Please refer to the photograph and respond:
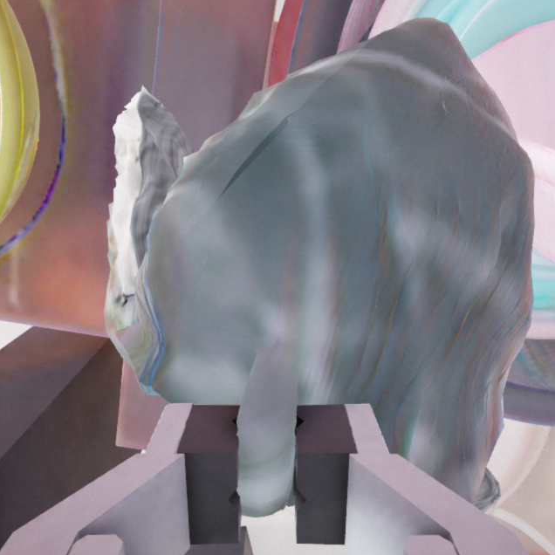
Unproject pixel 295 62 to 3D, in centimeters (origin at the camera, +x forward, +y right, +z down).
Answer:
(24.3, 1.0, -11.5)

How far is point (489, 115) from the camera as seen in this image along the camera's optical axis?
0.112 meters

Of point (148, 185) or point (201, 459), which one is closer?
point (201, 459)

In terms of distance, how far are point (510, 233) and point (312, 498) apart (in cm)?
6.9

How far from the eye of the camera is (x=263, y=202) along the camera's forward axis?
0.315 feet

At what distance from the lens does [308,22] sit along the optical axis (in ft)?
0.779

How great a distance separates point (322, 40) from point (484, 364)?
19.8 cm

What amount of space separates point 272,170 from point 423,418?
0.067 metres

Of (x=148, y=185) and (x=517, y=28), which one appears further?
(x=517, y=28)

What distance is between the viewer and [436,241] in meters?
0.097

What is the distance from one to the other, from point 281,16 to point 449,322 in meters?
0.353

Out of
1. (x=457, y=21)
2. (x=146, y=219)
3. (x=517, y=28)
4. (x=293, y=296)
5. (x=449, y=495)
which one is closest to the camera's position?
(x=449, y=495)

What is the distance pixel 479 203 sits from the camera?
98 mm

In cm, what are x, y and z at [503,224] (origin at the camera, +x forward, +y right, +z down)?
(9.8, 4.9, -1.1)

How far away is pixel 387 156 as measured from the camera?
4.02 inches

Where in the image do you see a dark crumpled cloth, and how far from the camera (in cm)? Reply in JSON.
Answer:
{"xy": [266, 289], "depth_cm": 9.2}

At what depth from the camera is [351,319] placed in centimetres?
9.2

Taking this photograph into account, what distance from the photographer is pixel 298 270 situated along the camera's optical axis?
0.092 m
